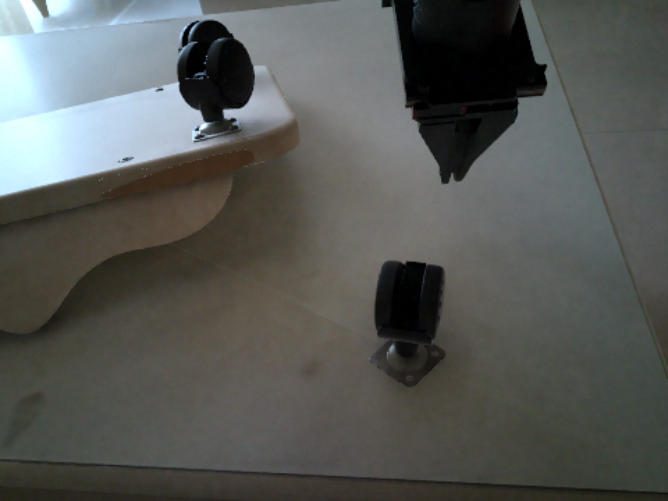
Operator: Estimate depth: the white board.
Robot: 38.3 cm
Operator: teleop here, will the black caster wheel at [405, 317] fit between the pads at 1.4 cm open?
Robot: nope
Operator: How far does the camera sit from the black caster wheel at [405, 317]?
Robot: 33.3 cm
